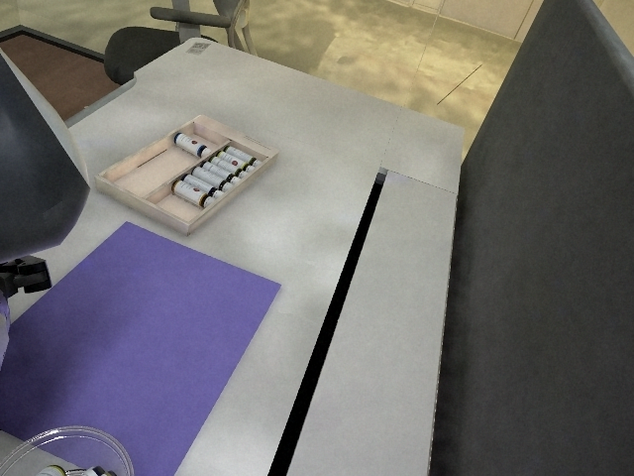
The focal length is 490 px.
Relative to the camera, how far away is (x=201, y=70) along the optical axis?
1.186 m

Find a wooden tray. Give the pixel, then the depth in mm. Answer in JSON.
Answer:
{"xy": [151, 185], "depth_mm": 826}

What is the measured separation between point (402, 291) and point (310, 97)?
62.9cm

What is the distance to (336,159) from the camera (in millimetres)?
1027

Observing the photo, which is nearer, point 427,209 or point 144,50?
point 427,209

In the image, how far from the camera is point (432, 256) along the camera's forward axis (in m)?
0.860

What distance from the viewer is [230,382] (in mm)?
594

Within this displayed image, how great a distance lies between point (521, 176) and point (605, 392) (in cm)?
45.6

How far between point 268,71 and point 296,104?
16.8cm

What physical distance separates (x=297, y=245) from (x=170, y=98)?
492 mm

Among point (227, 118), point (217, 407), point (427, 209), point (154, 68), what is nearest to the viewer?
point (217, 407)

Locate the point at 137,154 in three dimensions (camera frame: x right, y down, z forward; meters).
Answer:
(-0.307, -0.143, 0.839)

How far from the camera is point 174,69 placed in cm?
115.9

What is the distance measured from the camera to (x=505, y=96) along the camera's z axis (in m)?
1.079

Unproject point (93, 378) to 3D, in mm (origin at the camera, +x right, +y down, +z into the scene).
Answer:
(-253, 159, 557)

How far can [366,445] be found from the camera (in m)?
0.573

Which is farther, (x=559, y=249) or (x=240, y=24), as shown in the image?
(x=240, y=24)

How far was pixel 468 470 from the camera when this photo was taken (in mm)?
543

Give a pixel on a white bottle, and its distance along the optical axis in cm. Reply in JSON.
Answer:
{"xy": [194, 146], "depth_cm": 90.2}
